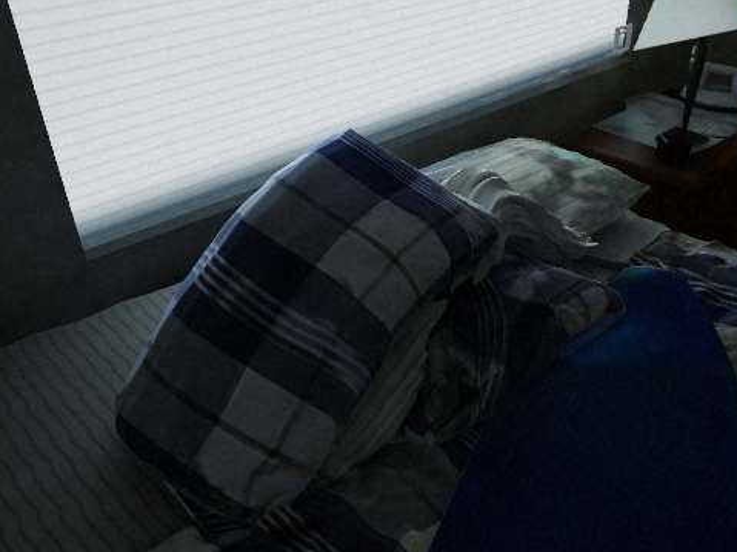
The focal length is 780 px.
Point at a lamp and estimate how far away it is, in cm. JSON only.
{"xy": [719, 2], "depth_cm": 187.7}
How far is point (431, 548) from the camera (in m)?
0.960
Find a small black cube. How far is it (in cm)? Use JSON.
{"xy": [676, 149], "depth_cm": 204.5}
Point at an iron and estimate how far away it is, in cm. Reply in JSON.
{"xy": [733, 96], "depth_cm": 238.2}
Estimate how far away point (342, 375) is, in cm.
103.4
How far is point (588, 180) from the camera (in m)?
1.683
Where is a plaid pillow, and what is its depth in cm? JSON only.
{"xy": [511, 317], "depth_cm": 122.3}
